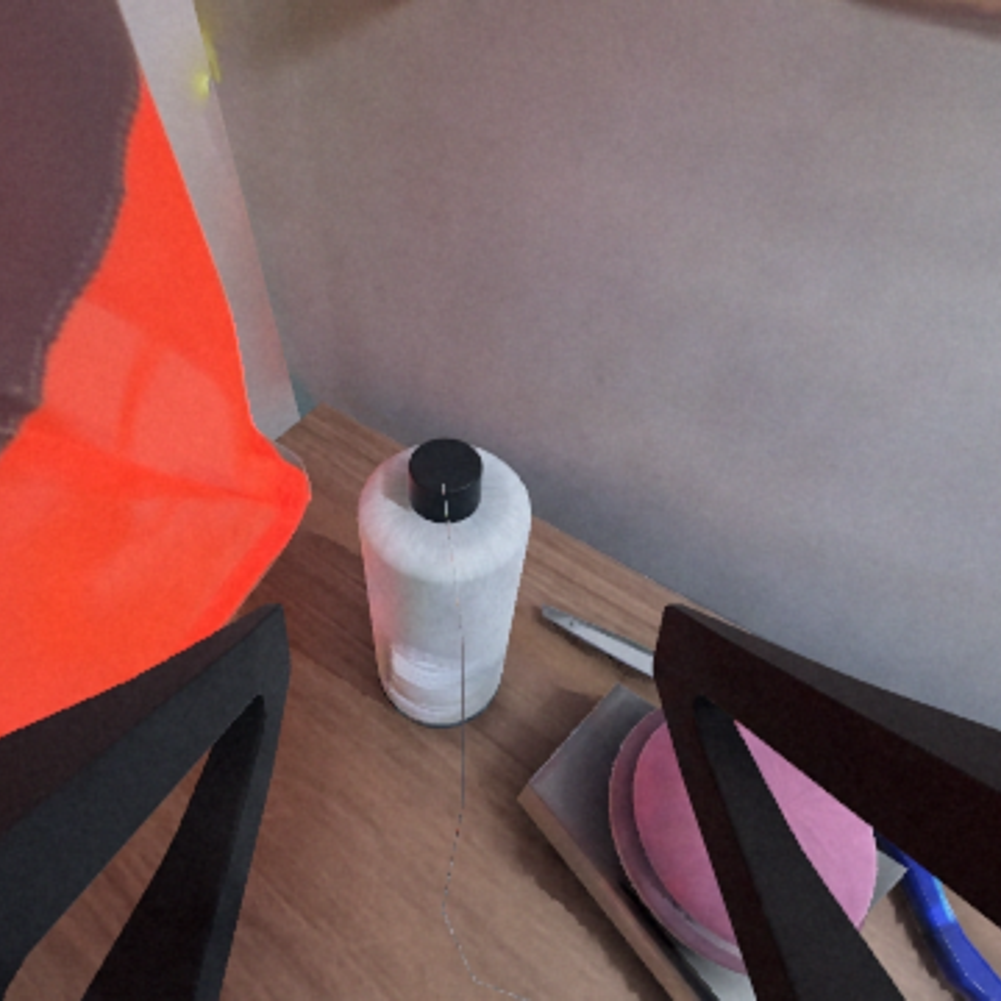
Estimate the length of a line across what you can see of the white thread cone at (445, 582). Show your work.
True size ≈ 4.1 cm
Edge pixels: (367, 582), (519, 582)
Apparent size = 519 - 367 = 152 px
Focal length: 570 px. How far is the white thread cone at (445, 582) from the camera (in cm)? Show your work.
Depth = focal length * true size / apparent size = 570 * 4.1 / 152 = 15.4 cm
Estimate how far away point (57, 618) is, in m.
0.141
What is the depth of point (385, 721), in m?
0.221
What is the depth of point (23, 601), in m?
0.130
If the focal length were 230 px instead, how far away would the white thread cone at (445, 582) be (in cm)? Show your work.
Depth = focal length * true size / apparent size = 230 * 4.1 / 152 = 6.2 cm
